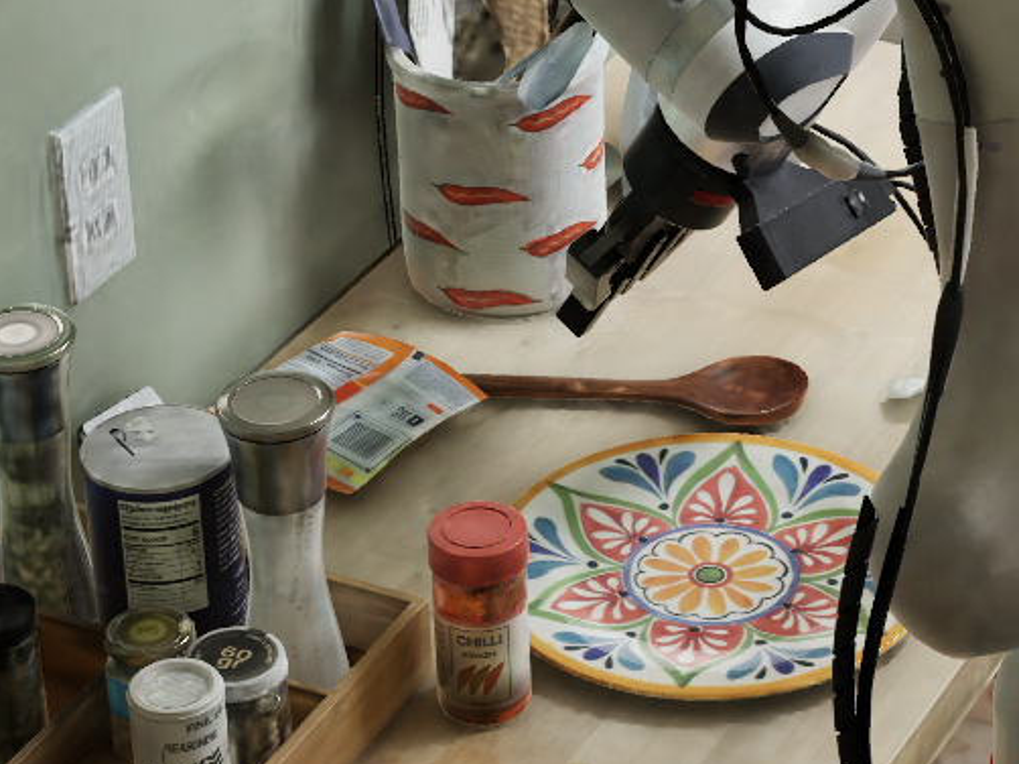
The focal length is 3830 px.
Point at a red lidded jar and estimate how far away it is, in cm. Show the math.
Position in the image: (492, 624)
Edge pixels: (436, 649), (529, 646)
Size in the image = √((529 − 436)² + (649 − 646)²) = 93 px
Physical size ≈ 5.2 cm
Distance = focal length × physical size ÷ size in the image = 3830 × 5.2 ÷ 93 = 214.2 cm
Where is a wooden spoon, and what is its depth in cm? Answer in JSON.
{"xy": [745, 378], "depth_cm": 243.4}
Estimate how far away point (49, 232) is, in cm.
221.2
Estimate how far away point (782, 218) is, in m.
2.241
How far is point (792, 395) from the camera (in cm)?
241.9
